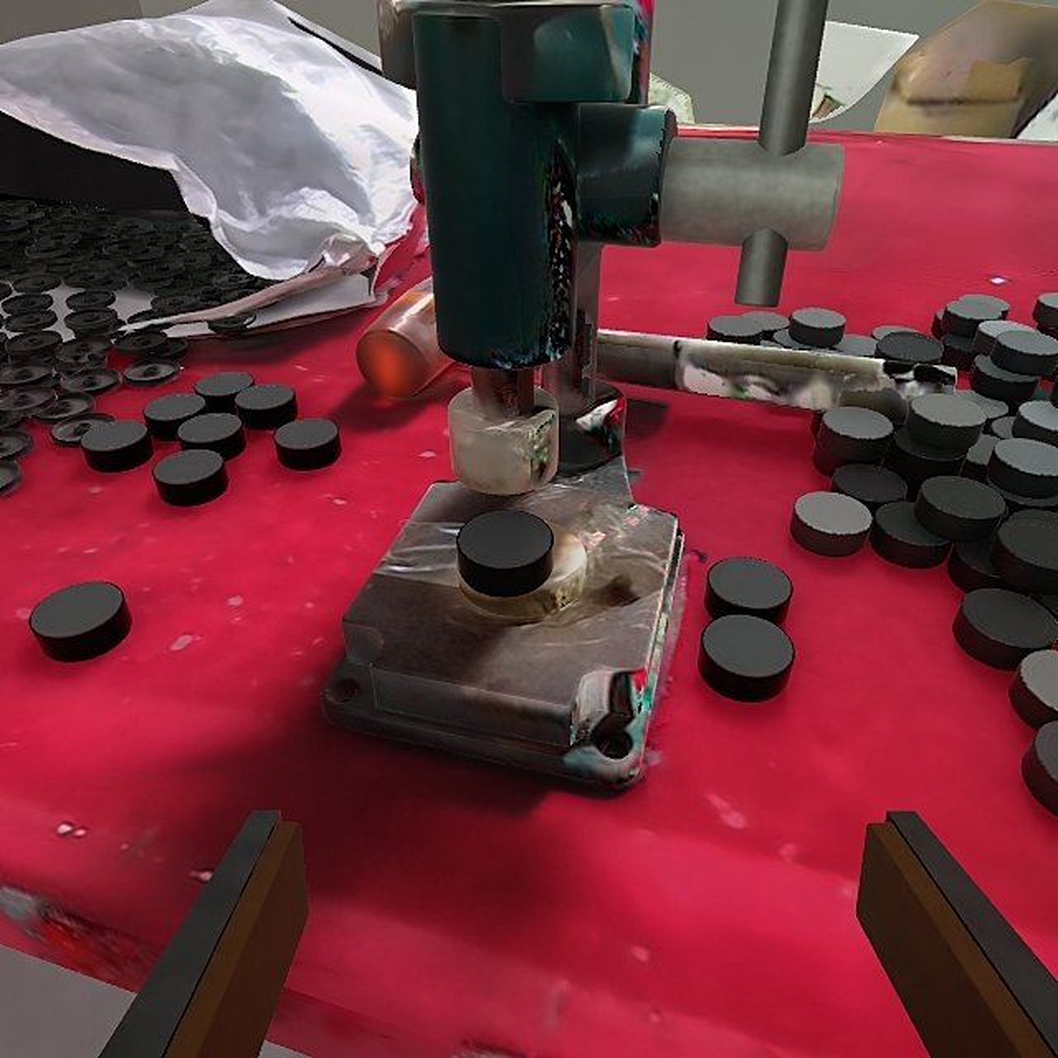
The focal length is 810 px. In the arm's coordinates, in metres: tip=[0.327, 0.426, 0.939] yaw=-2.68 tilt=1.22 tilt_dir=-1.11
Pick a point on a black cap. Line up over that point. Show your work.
Black cap: at (181, 488)
Where the gripper would land: below the picture
Gap right in the picture ≈ -0.178 m
Gap up in the picture ≈ 0.273 m
Picture right, in the arm's axes = (cos(yaw), sin(yaw)) = (cos(-2.68), sin(-2.68)) = (-0.895, -0.445)
Picture up, in the arm's axes = (-sin(yaw), cos(yaw)) = (0.445, -0.895)
Move = gap right × picture right + gap up × picture up = -0.178 × (-0.895, -0.445) + 0.273 × (0.445, -0.895) = (0.281, -0.165) m
Target = tip + move = (0.327, 0.426) + (0.281, -0.165) = (0.608, 0.261) m
Length of the move = √(0.281² + (-0.165)²) = 0.326 m
Lined up already (within 0.02 m)? 0.326 ≥ 0.02, so no
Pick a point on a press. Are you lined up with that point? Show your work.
Press: at (529, 157)
Where the gripper would land: below the picture
Gap right in the picture ≈ -0.007 m
Gap up in the picture ≈ 0.167 m
Picture right, in the arm's axes = (cos(yaw), sin(yaw)) = (cos(-2.68), sin(-2.68)) = (-0.895, -0.445)
Picture up, in the arm's axes = (-sin(yaw), cos(yaw)) = (0.445, -0.895)
Move = gap right × picture right + gap up × picture up = -0.007 × (-0.895, -0.445) + 0.167 × (0.445, -0.895) = (0.081, -0.146) m
Target = tip + move = (0.327, 0.426) + (0.081, -0.146) = (0.408, 0.280) m
Length of the move = √(0.081² + (-0.146)²) = 0.167 m
Lined up (within 0.02 m)? 0.167 ≥ 0.02, so no
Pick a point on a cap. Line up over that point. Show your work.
Cap: at (867, 478)
Where the gripper would land: below the picture
Gap right in the picture ≈ 0.157 m
Gap up in the picture ≈ 0.276 m
Picture right, in the arm's axes = (cos(yaw), sin(yaw)) = (cos(-2.68), sin(-2.68)) = (-0.895, -0.445)
Picture up, in the arm's axes = (-sin(yaw), cos(yaw)) = (0.445, -0.895)
Move = gap right × picture right + gap up × picture up = 0.157 × (-0.895, -0.445) + 0.276 × (0.445, -0.895) = (-0.018, -0.317) m
Target = tip + move = (0.327, 0.426) + (-0.018, -0.317) = (0.309, 0.109) m
Length of the move = √((-0.018)² + (-0.317)²) = 0.318 m
Lined up already (within 0.02 m)? 0.318 ≥ 0.02, so no
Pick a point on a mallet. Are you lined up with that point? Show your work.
Mallet: at (667, 357)
Where the gripper would land: below the picture
Gap right in the picture ≈ 0.070 m
Gap up in the picture ≈ 0.365 m
Picture right, in the arm's axes = (cos(yaw), sin(yaw)) = (cos(-2.68), sin(-2.68)) = (-0.895, -0.445)
Picture up, in the arm's axes = (-sin(yaw), cos(yaw)) = (0.445, -0.895)
Move = gap right × picture right + gap up × picture up = 0.070 × (-0.895, -0.445) + 0.365 × (0.445, -0.895) = (0.100, -0.358) m
Target = tip + move = (0.327, 0.426) + (0.100, -0.358) = (0.427, 0.068) m
Length of the move = √(0.100² + (-0.358)²) = 0.372 m
Lined up (within 0.02 m)? 0.372 ≥ 0.02, so no
